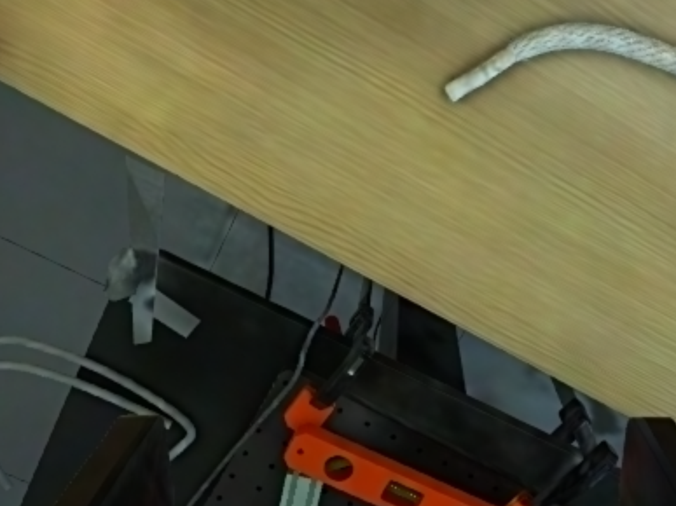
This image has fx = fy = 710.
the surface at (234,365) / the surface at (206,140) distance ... 7.3 inches
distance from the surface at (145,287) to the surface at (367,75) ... 9.6 inches
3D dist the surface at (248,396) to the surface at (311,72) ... 10.8 inches
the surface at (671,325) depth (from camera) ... 23.2 inches
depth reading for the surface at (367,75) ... 21.9 inches
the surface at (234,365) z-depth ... 23.9 inches
